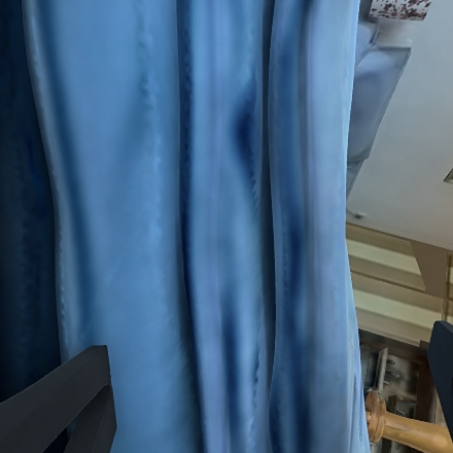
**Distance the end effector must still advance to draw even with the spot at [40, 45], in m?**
0.007 m

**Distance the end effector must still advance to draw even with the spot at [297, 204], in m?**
0.011 m

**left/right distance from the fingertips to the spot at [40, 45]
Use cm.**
left 5.1 cm

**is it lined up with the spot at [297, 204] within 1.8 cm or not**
nope

